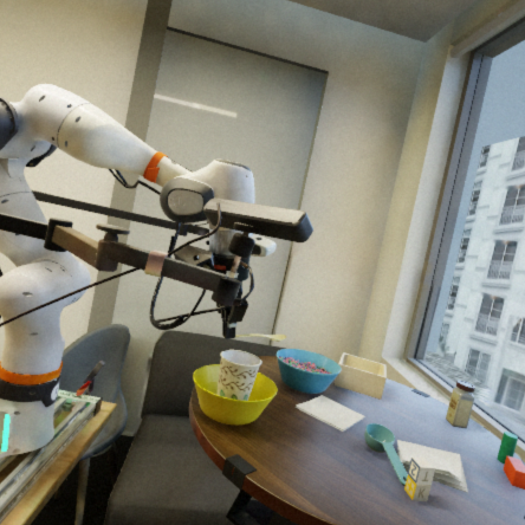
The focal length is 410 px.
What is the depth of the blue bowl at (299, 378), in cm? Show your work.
Physical size ≈ 14.7 cm
Opposite edges: (277, 364), (334, 378)
Size in pixels = √((334 - 277)² + (378 - 364)²) = 59 px
Distance from the camera = focal length × physical size / size in pixels = 410 × 14.7 / 59 = 102.2 cm
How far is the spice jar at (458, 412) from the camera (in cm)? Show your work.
Physical size ≈ 9.6 cm
Opposite edges: (455, 426), (464, 390)
Size in pixels = √((464 - 455)² + (426 - 390)²) = 37 px
Distance from the camera = focal length × physical size / size in pixels = 410 × 9.6 / 37 = 106.4 cm
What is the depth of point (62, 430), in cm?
98.6
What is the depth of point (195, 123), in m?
2.422
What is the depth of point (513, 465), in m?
0.842
